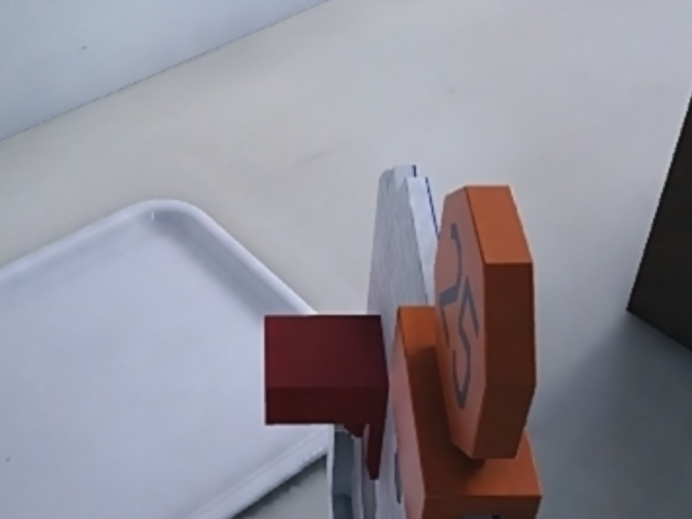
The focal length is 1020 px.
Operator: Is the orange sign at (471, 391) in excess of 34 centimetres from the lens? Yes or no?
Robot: No.
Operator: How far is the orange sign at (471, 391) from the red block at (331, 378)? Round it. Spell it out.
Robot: Ten centimetres.
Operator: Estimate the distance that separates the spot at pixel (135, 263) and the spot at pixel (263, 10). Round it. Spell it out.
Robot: Twenty-six centimetres.
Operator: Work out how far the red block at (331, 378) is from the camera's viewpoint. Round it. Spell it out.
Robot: Twenty-five centimetres.
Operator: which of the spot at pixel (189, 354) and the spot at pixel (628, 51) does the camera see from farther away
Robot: The spot at pixel (628, 51).
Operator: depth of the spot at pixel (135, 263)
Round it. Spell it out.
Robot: Fifty-six centimetres.
